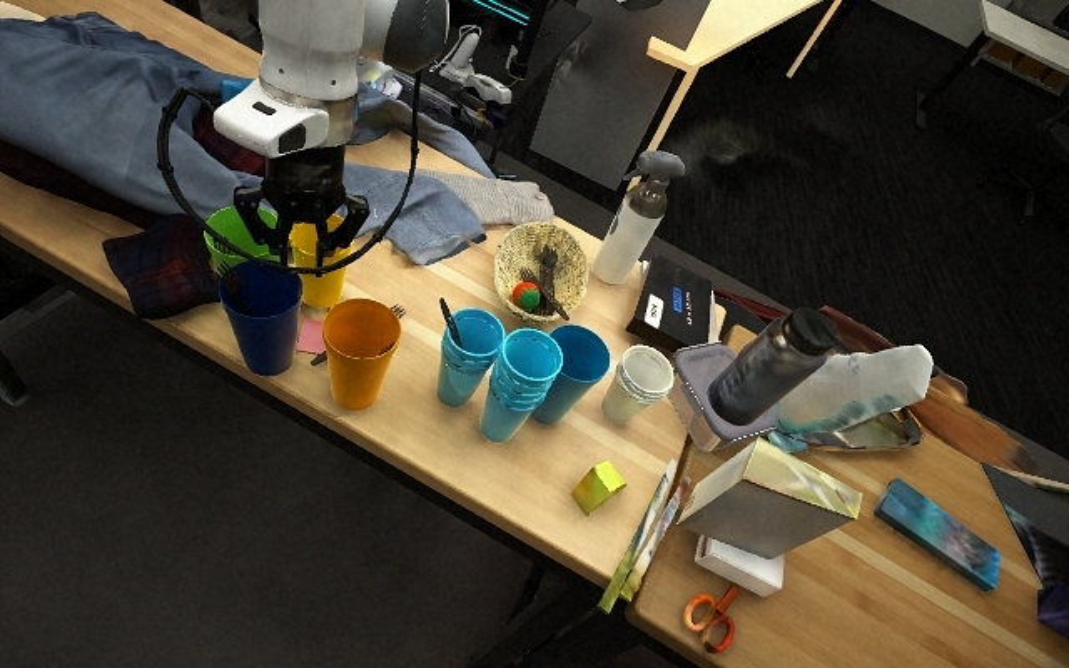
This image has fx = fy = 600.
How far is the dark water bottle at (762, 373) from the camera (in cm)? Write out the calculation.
Real size ≈ 8.1 cm
Opposite edges: (741, 352), (785, 395)
Size in pixels = √((785 − 741)² + (395 − 352)²) = 62 px
Distance = focal length × real size ÷ size in pixels = 600 × 8.1 ÷ 62 = 78.4 cm
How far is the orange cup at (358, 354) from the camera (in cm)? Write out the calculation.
Real size ≈ 7.6 cm
Opposite edges: (327, 354), (392, 354)
Size in pixels = 392 − 327 = 65 px
Distance = focal length × real size ÷ size in pixels = 600 × 7.6 ÷ 65 = 70.2 cm
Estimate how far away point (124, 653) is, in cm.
135.7
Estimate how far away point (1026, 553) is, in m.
1.000
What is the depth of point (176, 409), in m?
1.718
